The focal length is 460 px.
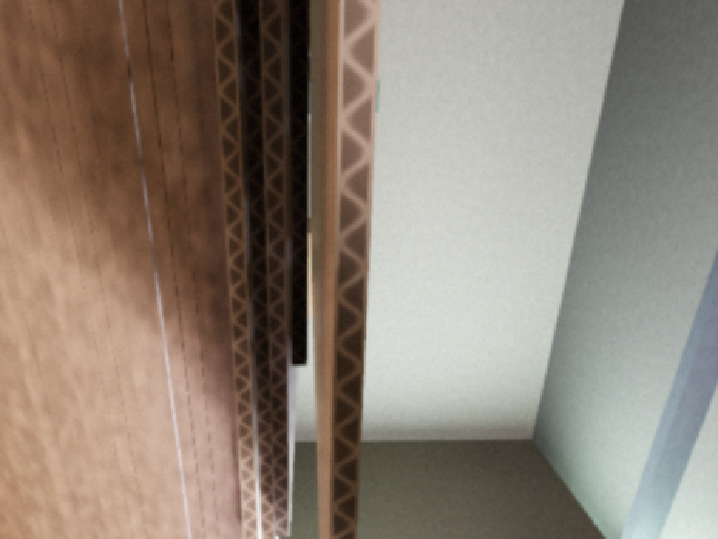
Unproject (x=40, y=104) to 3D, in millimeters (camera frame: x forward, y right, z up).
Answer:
(102, -72, 36)

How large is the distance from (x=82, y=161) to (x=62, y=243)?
21mm

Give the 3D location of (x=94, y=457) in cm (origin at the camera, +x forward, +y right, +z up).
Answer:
(12.7, -8.2, -5.8)

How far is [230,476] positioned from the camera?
129 mm

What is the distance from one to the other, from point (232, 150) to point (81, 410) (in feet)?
0.288

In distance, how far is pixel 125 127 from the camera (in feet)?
0.340

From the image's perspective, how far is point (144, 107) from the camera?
10.4 centimetres

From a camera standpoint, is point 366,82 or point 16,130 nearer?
point 366,82

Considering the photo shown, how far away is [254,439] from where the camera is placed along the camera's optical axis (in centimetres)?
11.9

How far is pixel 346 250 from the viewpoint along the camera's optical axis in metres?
0.062

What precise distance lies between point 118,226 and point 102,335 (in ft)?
0.102

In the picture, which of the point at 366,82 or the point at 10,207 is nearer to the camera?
the point at 366,82

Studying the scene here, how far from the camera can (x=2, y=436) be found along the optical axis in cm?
12.9

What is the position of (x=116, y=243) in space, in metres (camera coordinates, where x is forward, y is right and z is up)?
(0.109, -0.060, 0.006)

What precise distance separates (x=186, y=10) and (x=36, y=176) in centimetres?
5.2

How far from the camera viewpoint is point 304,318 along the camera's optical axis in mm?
134

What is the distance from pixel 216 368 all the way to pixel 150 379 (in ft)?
0.063

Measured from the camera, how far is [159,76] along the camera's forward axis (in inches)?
4.02

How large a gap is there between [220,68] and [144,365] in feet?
0.247

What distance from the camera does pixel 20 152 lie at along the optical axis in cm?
10.7
